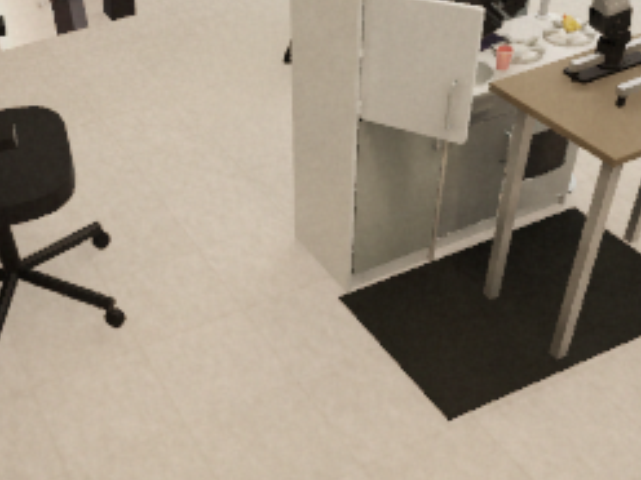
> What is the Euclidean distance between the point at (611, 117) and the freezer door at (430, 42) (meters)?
0.43 metres
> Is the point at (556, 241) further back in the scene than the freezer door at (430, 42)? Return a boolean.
true
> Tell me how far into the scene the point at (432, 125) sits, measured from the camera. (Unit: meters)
1.94 metres
